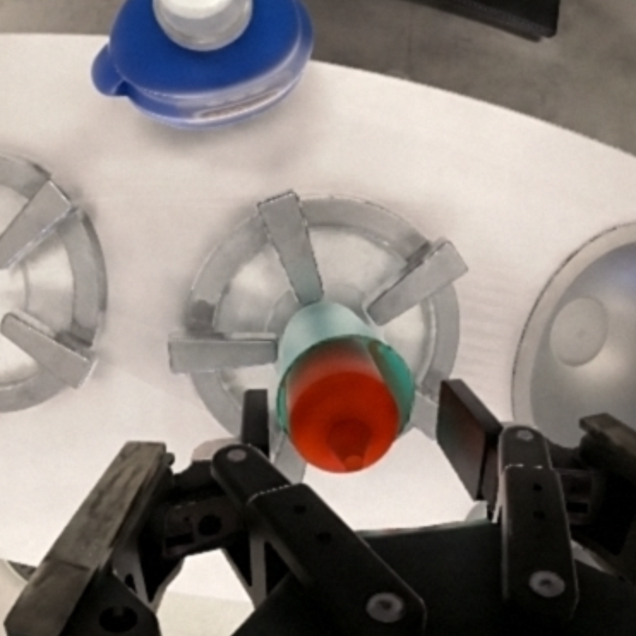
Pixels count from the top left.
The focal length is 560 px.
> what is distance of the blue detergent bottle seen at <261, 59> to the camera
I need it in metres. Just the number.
0.143
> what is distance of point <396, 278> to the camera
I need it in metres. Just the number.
0.243
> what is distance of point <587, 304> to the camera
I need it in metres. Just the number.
0.348
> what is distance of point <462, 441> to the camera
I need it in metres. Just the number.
0.152
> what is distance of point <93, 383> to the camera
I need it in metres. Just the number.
0.262
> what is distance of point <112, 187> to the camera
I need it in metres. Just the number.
0.238
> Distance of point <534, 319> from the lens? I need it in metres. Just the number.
0.275
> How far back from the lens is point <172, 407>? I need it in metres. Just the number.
0.270
